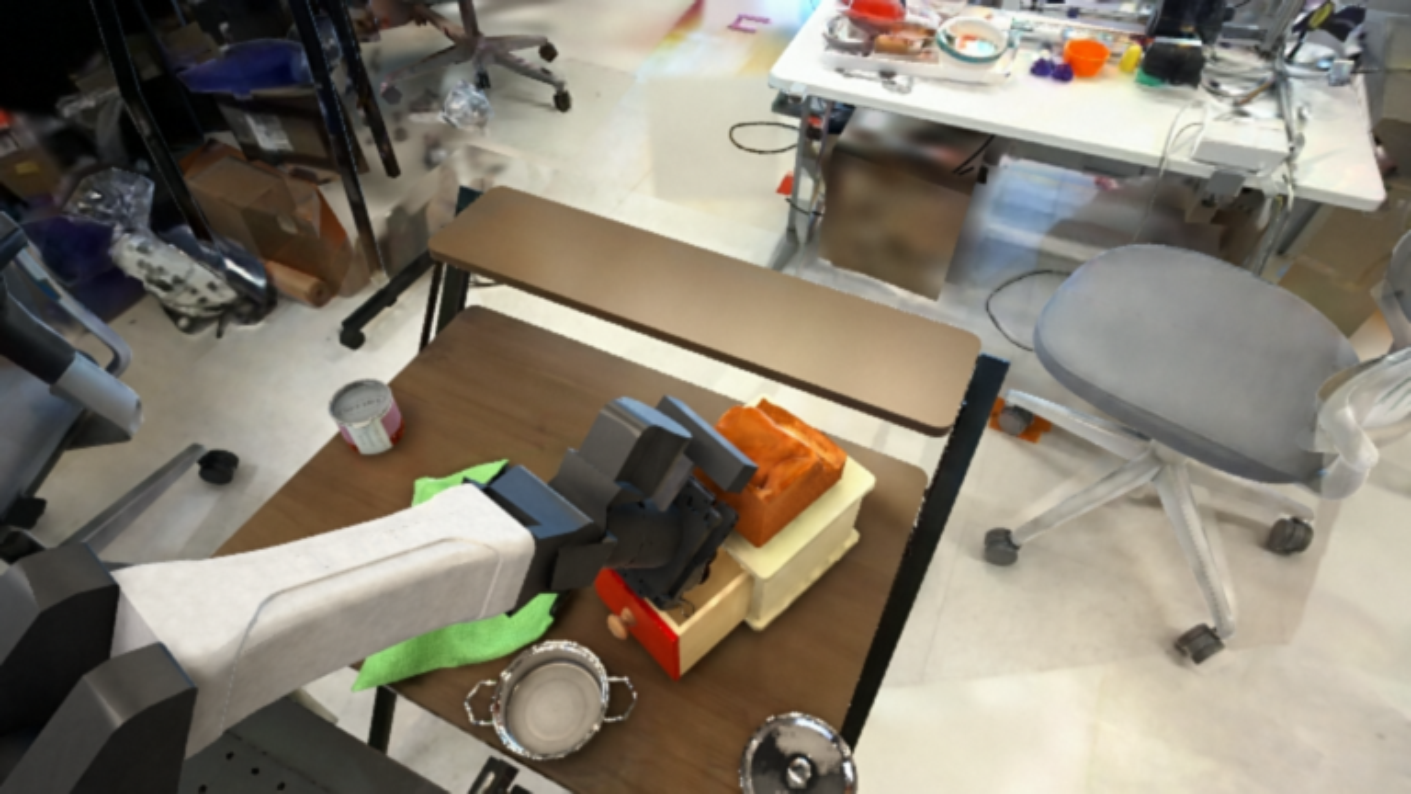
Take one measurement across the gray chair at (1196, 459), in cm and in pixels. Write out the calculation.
Real span: about 77.4 cm
Edges: (1196, 252), (1196, 665)
Span in pixels = 665 - 252 = 413 px
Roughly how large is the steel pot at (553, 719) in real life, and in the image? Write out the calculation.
Real span: about 10.1 cm
Edges: (518, 655), (582, 747)
Span in pixels = sqrt((582 - 518)^2 + (747 - 655)^2) = 112 px
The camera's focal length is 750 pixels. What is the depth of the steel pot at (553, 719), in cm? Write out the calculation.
Depth = focal length * real span / span in pixels = 750 * 10.1 / 112 = 67.6 cm
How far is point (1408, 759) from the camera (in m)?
1.316
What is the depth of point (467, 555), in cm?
38.7
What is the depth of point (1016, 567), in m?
1.546
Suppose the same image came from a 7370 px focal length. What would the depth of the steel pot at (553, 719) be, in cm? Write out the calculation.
Depth = focal length * real span / span in pixels = 7370 * 10.1 / 112 = 664.6 cm
